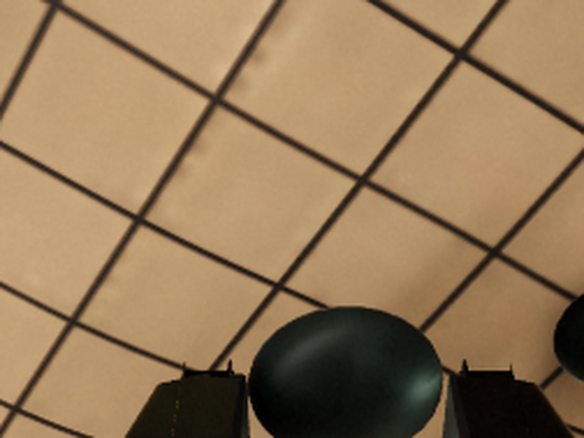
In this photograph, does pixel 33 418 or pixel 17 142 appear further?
pixel 33 418

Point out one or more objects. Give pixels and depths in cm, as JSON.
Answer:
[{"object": "black go stone", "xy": [383, 383], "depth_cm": 9.1}]

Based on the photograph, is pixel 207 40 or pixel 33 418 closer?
pixel 207 40

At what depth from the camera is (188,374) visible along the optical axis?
0.094 metres

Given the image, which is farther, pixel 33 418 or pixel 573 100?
pixel 33 418

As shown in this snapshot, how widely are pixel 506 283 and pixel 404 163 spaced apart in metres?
0.027

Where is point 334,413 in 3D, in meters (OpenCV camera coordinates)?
(0.004, 0.020, 0.092)

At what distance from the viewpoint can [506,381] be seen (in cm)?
9.0

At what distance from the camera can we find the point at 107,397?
5.82 inches

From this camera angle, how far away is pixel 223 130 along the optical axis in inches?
4.68

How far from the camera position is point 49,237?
13.0 cm

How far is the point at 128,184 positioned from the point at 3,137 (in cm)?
1.8

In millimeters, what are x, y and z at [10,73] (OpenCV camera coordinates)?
(-37, -19, 117)

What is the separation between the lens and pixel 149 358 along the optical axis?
0.469ft

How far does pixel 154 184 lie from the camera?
0.407 ft

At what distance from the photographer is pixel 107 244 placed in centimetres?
13.0

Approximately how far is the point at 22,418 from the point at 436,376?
85mm
